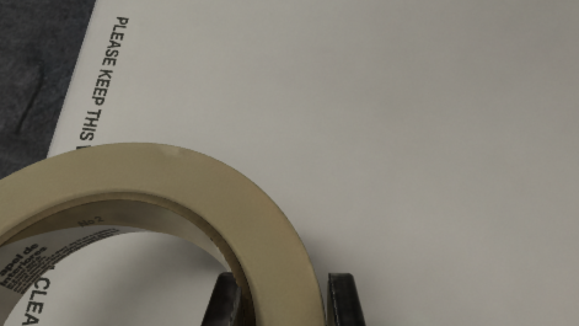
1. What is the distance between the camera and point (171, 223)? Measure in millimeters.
Approx. 132 millimetres
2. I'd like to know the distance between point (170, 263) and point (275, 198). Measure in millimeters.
Approx. 52 millimetres
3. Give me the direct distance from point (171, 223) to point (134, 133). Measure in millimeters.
Approx. 82 millimetres
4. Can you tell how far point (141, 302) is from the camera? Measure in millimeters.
Approx. 177 millimetres
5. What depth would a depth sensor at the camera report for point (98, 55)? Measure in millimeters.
Approx. 212 millimetres
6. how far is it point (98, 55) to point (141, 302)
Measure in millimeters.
Approx. 119 millimetres
